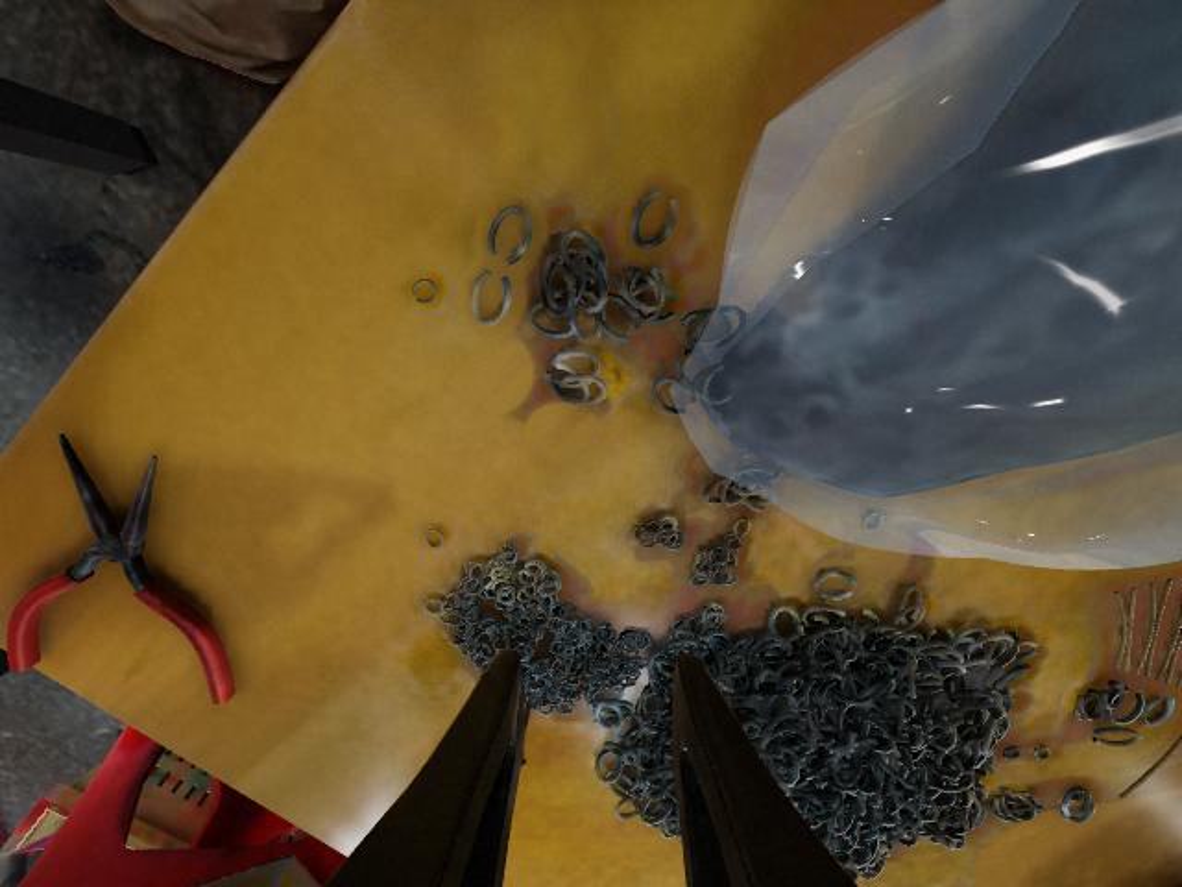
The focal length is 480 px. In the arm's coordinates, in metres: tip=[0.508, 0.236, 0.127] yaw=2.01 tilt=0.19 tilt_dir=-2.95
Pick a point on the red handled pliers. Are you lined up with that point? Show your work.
Red handled pliers: pixel (24, 629)
Spot straight below the gripper: (588, 475)
Gap right in the image ≈ -0.237 m
Gap up in the image ≈ -0.067 m
Image right, in the arm's axes = (cos(yaw), sin(yaw)) = (cos(2.01), sin(2.01)) = (-0.425, 0.905)
Image up, in the arm's axes = (-sin(yaw), cos(yaw)) = (-0.905, -0.425)
Move = gap right × image right + gap up × image up = -0.237 × (-0.425, 0.905) + (-0.067) × (-0.905, -0.425) = (0.161, -0.186) m
New position = tip + move = (0.508, 0.236) + (0.161, -0.186) = (0.669, 0.050) m
Distance to move = √(0.161² + (-0.186)²) = 0.246 m
Lined up (within 0.02 m)? 0.246 ≥ 0.02, so no
